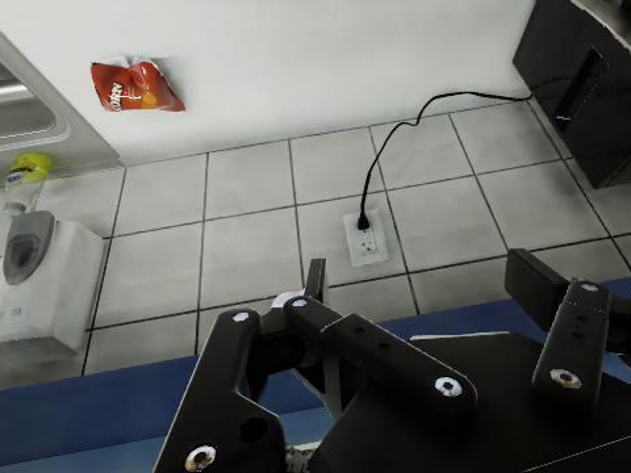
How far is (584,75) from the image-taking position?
52.2 centimetres

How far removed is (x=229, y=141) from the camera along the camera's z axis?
846 mm

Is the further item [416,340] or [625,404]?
[416,340]

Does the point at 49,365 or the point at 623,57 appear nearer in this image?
the point at 623,57

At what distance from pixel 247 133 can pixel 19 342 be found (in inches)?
22.49

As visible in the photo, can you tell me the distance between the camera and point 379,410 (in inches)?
2.90

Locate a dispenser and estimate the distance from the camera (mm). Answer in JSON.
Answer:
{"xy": [25, 241], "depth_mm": 667}

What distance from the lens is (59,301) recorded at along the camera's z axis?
0.644 m

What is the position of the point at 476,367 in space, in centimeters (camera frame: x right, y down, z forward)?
(4.1, 3.3, 8.2)

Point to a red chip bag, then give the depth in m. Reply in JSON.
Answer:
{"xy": [138, 78], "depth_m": 0.646}

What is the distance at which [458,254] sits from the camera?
0.635 metres

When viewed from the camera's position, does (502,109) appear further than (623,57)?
Yes

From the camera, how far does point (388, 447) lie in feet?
0.212

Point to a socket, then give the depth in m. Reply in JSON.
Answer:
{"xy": [372, 239], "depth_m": 0.671}

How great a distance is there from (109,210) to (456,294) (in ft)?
2.543

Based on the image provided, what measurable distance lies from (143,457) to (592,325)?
282 millimetres

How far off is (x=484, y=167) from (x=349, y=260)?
37.6cm

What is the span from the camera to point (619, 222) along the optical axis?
23.91 inches

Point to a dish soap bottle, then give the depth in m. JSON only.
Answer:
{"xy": [25, 184], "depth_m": 0.781}

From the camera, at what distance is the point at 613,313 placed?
3.96 inches

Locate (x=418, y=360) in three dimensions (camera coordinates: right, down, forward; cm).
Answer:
(2.5, 2.9, 7.7)
